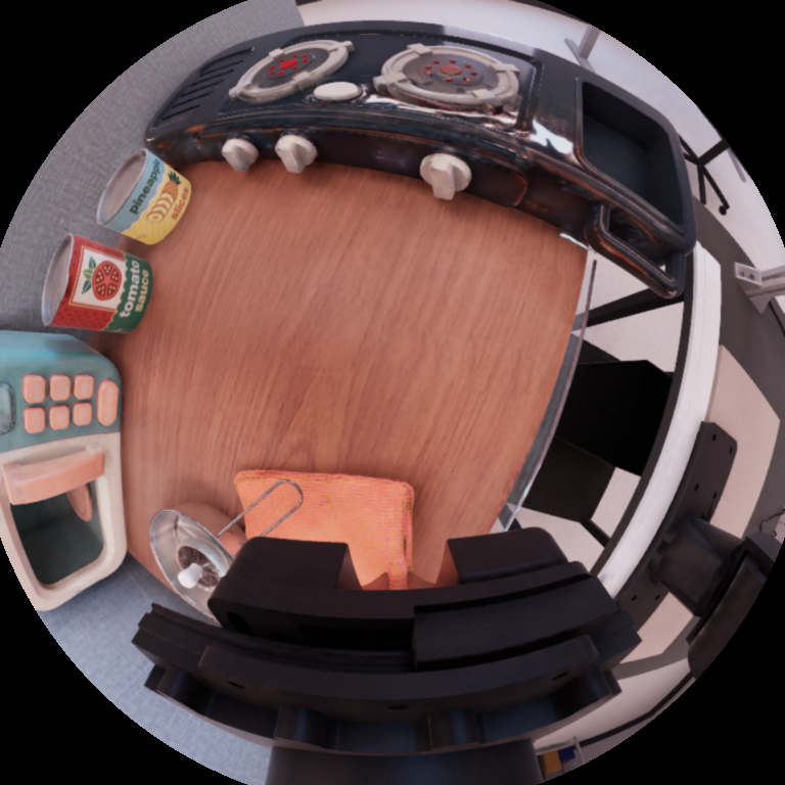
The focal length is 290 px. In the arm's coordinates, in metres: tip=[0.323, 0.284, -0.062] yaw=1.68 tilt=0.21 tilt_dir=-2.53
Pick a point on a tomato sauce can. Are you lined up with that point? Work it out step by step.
Tomato sauce can: at (103, 272)
Spot straight below the gripper: (399, 556)
Gap right in the image ≈ -0.190 m
Gap up in the image ≈ 0.187 m
Image right, in the arm's axes = (cos(yaw), sin(yaw)) = (cos(1.68), sin(1.68)) = (-0.109, 0.994)
Image up, in the arm's axes = (-sin(yaw), cos(yaw)) = (-0.994, -0.109)
Move = gap right × image right + gap up × image up = -0.190 × (-0.109, 0.994) + 0.187 × (-0.994, -0.109) = (-0.165, -0.209) m
Goal = tip + move = (0.323, 0.284) + (-0.165, -0.209) = (0.158, 0.075) m
Length of the move = √((-0.165)² + (-0.209)²) = 0.266 m
Lined up (within 0.02 m)? 0.266 ≥ 0.02, so no
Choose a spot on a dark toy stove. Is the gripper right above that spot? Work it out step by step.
Dark toy stove: at (362, 102)
Spot straight below the gripper: (399, 556)
Gap right in the image ≈ -0.010 m
Gap up in the image ≈ 0.259 m
Image right, in the arm's axes = (cos(yaw), sin(yaw)) = (cos(1.68), sin(1.68)) = (-0.109, 0.994)
Image up, in the arm's axes = (-sin(yaw), cos(yaw)) = (-0.994, -0.109)
Move = gap right × image right + gap up × image up = -0.010 × (-0.109, 0.994) + 0.259 × (-0.994, -0.109) = (-0.256, -0.038) m
Goal = tip + move = (0.323, 0.284) + (-0.256, -0.038) = (0.067, 0.246) m
Length of the move = √((-0.256)² + (-0.038)²) = 0.259 m
Lined up (within 0.02 m)? 0.259 ≥ 0.02, so no
